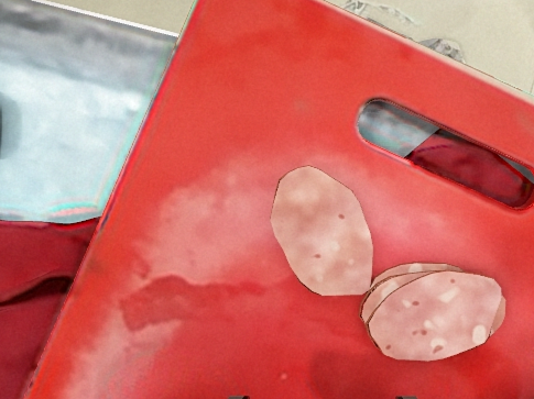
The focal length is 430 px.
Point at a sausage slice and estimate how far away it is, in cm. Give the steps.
Pixel: (333, 264)
Endpoints: (299, 167), (343, 294)
Size in pixels = √((343 - 299)² + (294 - 167)²) = 134 px
Physical size ≈ 6.1 cm
Distance from the camera = focal length · physical size / size in pixels = 430 · 6.1 / 134 = 19.6 cm
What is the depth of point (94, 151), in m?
0.206
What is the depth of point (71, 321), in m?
0.198
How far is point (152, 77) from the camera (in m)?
0.204
